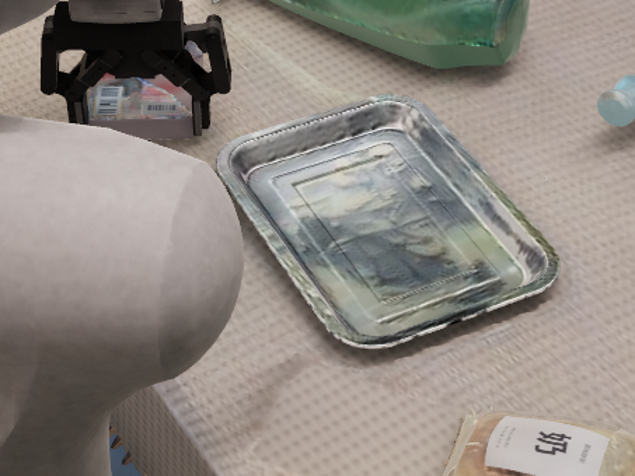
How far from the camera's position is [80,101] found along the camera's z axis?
123.9 centimetres

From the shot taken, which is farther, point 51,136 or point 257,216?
point 257,216

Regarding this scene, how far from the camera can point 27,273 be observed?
0.62 metres

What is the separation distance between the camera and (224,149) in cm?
123.8

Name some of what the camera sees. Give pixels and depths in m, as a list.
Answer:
- green bottle (404, 10): 1.308 m
- silver tray (337, 223): 1.201 m

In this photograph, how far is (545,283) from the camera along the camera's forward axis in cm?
112.7

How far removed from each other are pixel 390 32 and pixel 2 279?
749mm

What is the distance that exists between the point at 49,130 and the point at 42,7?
5.3cm

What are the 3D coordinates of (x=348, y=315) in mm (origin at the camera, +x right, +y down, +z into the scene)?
(22, 56, 1128)

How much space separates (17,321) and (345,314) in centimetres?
52.0

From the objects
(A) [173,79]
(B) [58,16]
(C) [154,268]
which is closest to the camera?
(C) [154,268]

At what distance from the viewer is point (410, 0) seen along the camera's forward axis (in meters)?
1.30

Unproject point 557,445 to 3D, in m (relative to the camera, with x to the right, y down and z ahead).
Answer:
(0.148, 0.129, 0.975)

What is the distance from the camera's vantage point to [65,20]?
3.629 feet

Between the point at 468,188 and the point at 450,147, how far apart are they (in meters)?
0.04

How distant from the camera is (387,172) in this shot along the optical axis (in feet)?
4.09

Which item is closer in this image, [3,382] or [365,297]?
[3,382]

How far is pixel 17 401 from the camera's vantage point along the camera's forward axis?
66.1cm
